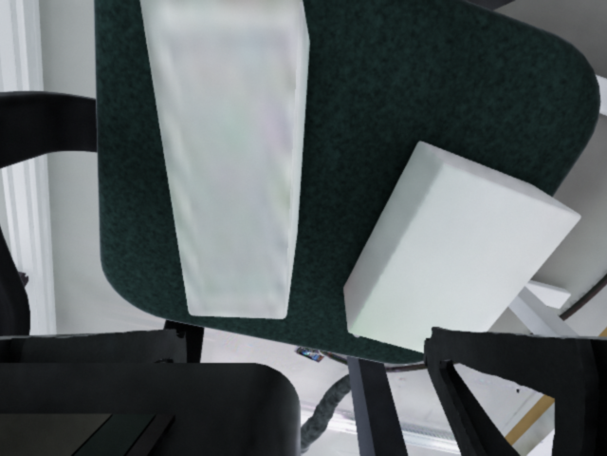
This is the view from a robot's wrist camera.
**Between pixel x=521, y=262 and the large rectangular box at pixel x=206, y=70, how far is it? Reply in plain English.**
They're about 31.3 centimeters apart.

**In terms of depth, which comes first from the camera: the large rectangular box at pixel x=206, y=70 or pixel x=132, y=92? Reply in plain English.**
The large rectangular box at pixel x=206, y=70 is closest.

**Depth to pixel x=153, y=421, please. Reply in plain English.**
Roughly 2.5 centimeters.

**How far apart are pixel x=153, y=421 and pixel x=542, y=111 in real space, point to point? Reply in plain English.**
Looks like 39.0 centimeters.

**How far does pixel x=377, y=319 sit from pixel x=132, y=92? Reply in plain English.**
Estimated: 34.0 centimeters.

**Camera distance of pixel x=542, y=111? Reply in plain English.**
That's 28.8 centimeters.

